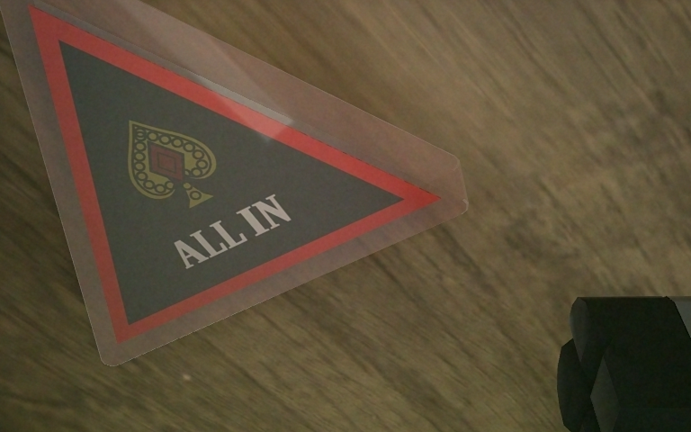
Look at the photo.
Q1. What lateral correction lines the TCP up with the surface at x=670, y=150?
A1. 60 millimetres right

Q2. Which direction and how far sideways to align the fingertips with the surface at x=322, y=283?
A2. 7 millimetres right

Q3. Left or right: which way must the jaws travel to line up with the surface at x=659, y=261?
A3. Right

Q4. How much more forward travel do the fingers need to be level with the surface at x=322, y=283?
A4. Roughly 34 millimetres

